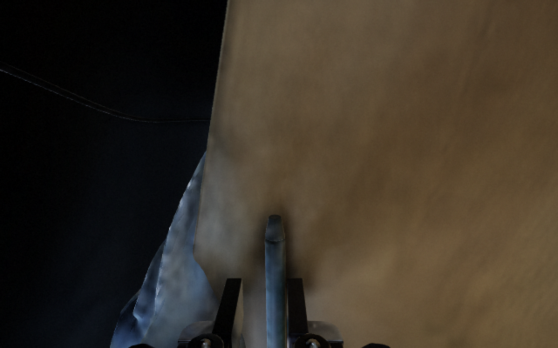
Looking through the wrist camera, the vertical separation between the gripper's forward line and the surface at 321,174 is 5.7 cm up.
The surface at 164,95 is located 11.2 cm from the end effector's fingertips.
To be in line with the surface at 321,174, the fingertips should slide 2.5 cm right.
